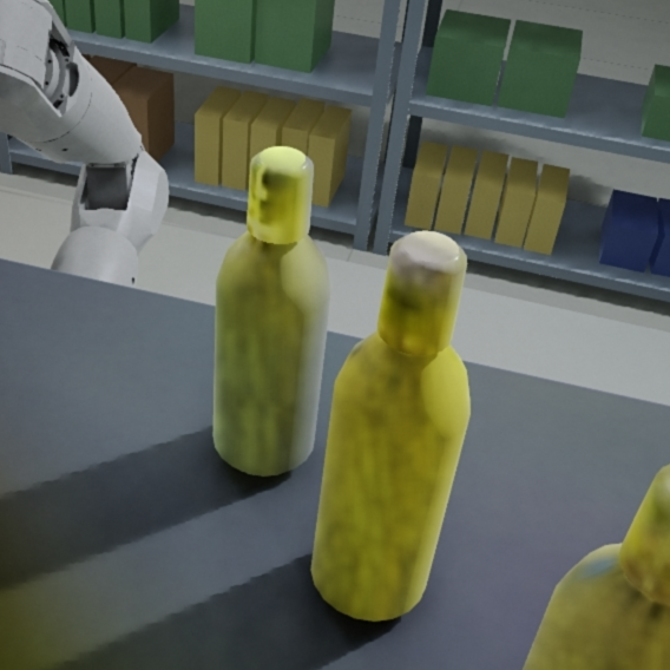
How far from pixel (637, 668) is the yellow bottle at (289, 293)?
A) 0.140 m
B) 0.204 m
A)
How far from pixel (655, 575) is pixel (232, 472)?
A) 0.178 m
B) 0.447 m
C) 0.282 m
A)
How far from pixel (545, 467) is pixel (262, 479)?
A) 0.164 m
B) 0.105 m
B)
